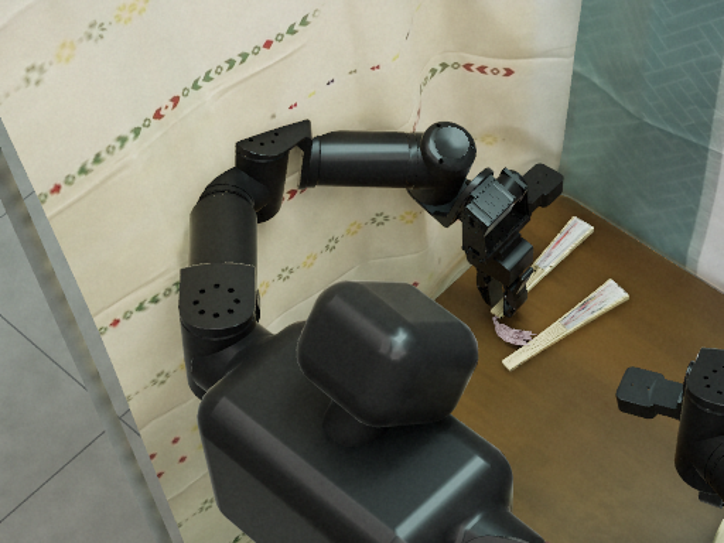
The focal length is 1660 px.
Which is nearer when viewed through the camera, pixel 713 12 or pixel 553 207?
pixel 713 12

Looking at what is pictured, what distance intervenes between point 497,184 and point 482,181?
2.0 cm

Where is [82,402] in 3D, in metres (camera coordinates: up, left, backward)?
(-0.260, 0.555, -3.293)

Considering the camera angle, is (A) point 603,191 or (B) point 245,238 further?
(A) point 603,191

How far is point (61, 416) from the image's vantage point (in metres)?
3.279

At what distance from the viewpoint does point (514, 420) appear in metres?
2.287

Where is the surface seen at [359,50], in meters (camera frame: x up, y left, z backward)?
(0.280, 0.003, -2.097)

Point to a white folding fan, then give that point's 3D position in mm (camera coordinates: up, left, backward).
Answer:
(566, 236), at (51, -303, -2456)

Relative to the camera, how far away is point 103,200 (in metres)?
1.964

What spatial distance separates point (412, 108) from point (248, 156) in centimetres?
28.0

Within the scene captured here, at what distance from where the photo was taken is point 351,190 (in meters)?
2.289

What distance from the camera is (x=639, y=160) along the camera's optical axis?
2315 mm

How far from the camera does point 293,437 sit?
175.0 cm

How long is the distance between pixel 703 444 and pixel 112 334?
0.783 m

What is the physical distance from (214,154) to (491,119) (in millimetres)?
527

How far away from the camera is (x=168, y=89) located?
1941mm

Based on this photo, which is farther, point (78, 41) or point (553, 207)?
point (553, 207)

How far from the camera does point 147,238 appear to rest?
2046 millimetres
